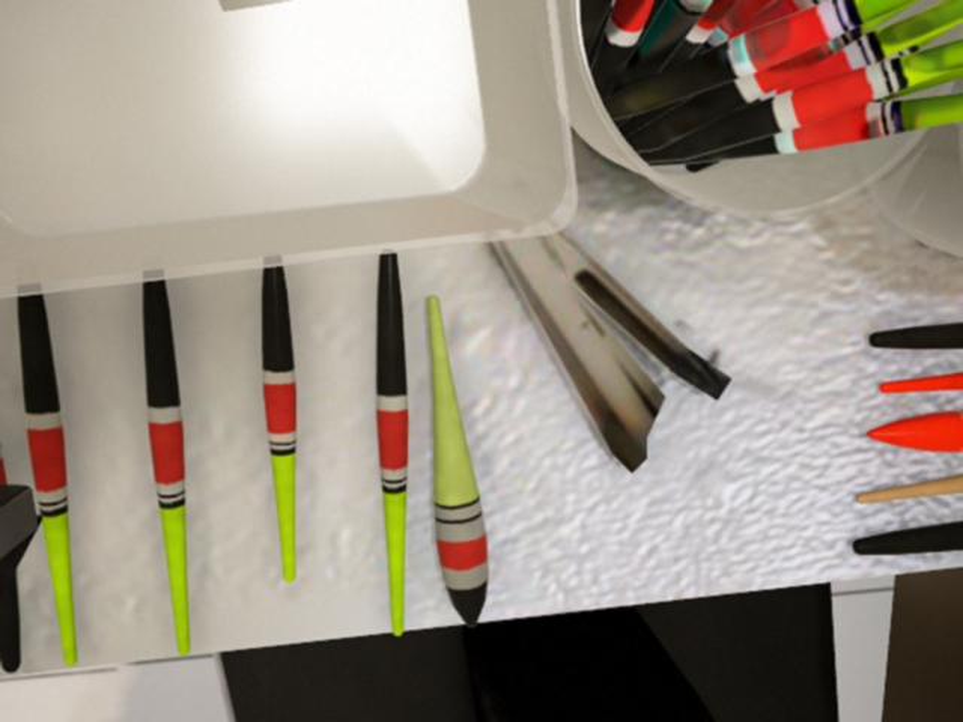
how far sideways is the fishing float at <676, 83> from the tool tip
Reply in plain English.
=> The TCP must translate sideways to align with the fishing float at <676, 83>, by 111 mm right.
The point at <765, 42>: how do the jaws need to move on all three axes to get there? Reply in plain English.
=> The TCP reaches the point at <765, 42> after a tool-frame translation of 132 mm right, 10 mm up and 123 mm forward.
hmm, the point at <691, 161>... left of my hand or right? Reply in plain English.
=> Relative to my fingers, the point at <691, 161> is on my right.
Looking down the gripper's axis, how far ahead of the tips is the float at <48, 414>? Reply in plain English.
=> The approach-axis offset between the TCP and the float at <48, 414> is 110 mm.
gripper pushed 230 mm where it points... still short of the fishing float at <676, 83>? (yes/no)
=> no
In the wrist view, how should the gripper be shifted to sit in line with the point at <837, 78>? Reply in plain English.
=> Relative to where the gripper currently aims, the point at <837, 78> lies 151 mm right and 1 mm up.
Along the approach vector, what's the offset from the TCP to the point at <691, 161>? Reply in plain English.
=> The fingertips would come level with the point at <691, 161> after a forward move of 150 mm.
